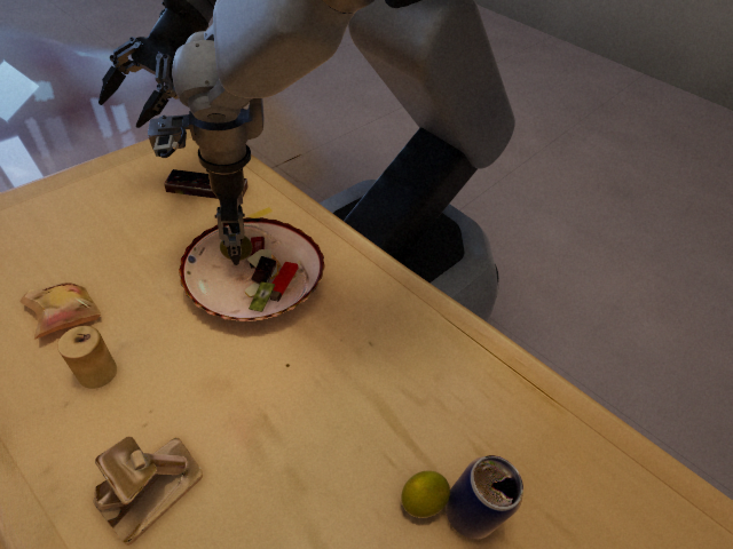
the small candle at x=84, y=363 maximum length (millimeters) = 93
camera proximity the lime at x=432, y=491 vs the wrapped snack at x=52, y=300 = lime
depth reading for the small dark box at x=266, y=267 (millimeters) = 788
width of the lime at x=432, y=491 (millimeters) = 60
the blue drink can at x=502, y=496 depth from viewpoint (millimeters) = 520
